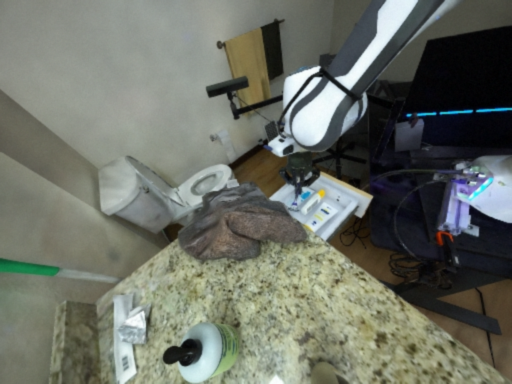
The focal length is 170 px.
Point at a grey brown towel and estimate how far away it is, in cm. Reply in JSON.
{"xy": [247, 208], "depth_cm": 44.0}
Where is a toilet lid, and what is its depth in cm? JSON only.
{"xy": [138, 163], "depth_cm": 106.5}
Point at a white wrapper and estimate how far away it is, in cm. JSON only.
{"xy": [123, 359], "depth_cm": 34.4}
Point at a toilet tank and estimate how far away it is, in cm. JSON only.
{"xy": [120, 185], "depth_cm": 85.3}
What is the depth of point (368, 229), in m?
1.226
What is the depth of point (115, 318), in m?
0.395
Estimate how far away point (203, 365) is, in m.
0.226
